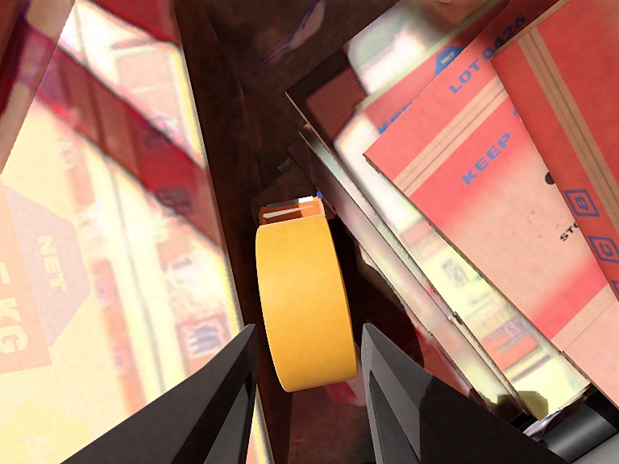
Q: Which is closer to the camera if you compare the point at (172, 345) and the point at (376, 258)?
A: The point at (172, 345)
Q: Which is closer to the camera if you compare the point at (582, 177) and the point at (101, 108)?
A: The point at (101, 108)
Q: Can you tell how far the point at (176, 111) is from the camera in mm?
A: Roughly 223 mm
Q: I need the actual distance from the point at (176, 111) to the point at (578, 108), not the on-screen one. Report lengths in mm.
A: Roughly 279 mm
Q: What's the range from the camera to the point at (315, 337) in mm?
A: Roughly 214 mm
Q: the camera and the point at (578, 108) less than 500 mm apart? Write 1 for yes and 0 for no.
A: 1
